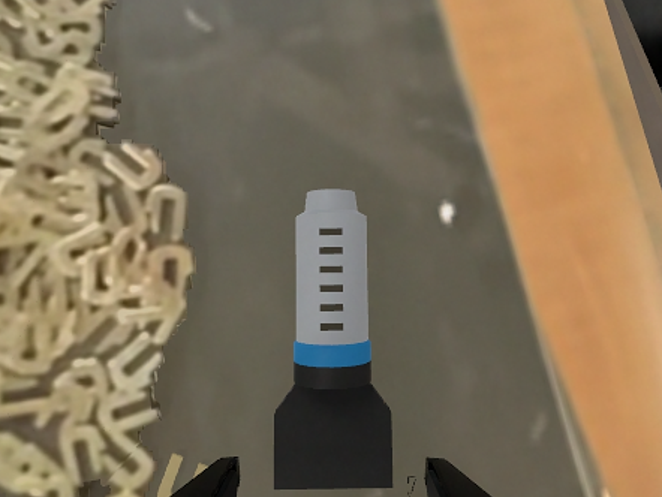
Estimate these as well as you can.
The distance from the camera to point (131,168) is 10.7 centimetres.
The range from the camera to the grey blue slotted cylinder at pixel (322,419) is 10.1 centimetres.
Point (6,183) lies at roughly 10.3 centimetres from the camera.
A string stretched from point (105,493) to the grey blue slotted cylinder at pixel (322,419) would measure 4.9 centimetres.
